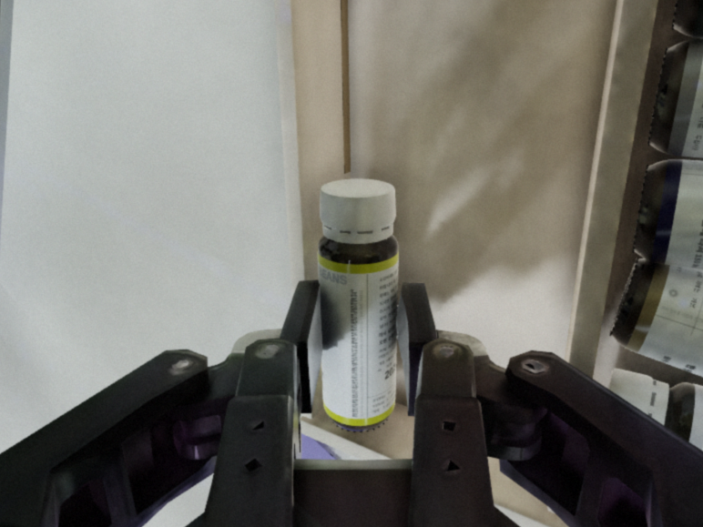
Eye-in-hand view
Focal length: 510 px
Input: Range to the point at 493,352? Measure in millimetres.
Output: About 166 millimetres.
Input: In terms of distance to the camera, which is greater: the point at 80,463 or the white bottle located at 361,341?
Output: The white bottle located at 361,341.
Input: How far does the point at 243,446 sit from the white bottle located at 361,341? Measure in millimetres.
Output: About 71 millimetres.
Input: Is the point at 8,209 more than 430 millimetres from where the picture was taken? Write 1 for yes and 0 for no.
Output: 0
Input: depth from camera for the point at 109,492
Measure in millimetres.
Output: About 97 millimetres.
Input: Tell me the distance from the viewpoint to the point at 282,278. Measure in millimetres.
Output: About 211 millimetres.
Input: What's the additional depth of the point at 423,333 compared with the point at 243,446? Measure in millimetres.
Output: About 44 millimetres.
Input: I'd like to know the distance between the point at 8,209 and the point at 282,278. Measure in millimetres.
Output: About 210 millimetres.
